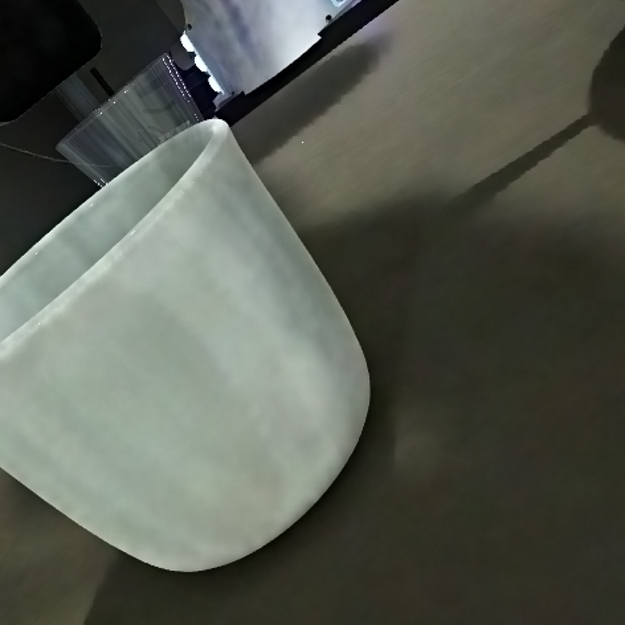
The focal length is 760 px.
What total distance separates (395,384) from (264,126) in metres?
0.401

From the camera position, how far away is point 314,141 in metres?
0.429

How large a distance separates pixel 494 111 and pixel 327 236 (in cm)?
7.7

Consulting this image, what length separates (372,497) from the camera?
0.525 ft

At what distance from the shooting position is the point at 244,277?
14.5 centimetres

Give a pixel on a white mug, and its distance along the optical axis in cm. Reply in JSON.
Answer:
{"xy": [253, 400], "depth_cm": 14.6}

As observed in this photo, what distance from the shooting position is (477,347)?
0.180 m

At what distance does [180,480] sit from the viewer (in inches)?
5.69

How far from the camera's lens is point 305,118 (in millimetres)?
489

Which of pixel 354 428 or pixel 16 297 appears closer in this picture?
pixel 354 428

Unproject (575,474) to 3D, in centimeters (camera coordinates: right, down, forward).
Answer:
(4.6, 2.8, 13.2)

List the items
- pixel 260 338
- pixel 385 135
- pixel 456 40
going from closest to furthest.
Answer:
pixel 260 338
pixel 385 135
pixel 456 40

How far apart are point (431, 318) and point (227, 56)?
25.48 inches

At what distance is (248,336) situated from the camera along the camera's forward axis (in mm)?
144

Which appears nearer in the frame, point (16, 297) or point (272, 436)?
point (272, 436)

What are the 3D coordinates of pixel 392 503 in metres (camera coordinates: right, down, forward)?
(0.017, 0.040, 0.155)

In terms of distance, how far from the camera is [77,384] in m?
0.132

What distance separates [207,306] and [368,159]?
8.59 inches
